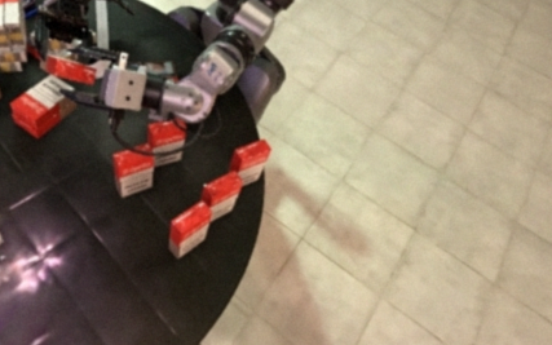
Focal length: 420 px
Query: Give me the range from the camera to the cigarette pack @ (225, 199). (in meters) Use a full sentence.
Result: Measured from the camera, the cigarette pack @ (225, 199) is 0.63 m away.
Query: Estimate the camera's range to the point at (164, 278). (in meters) Use a full sentence.
Result: In camera coordinates, the point at (164, 278) has a depth of 0.60 m.
Query: What is the distance between the camera and the point at (454, 87)? (in meters) Use a full sentence.
Result: The image puts the point at (454, 87) at a depth of 2.21 m.
Query: Please report the distance between the lens and the point at (272, 341). (in meters) Use a full sentence.
Result: The range from the camera to the point at (272, 341) is 1.35 m.
Query: Report the depth value at the point at (189, 94). (in meters) Use a full sentence.
Result: The distance between the lens and the point at (189, 94) is 0.56 m.
Query: What is the direct line distance between the point at (454, 87) and the cigarette pack @ (225, 199)? (in meters) Use a full sentence.
Result: The distance separating the point at (454, 87) and the cigarette pack @ (225, 199) is roughly 1.86 m.
Query: How far is the point at (438, 120) from me, looking through this camera? (in meters) Use a full sentence.
Result: The image puts the point at (438, 120) at a depth of 2.06 m.
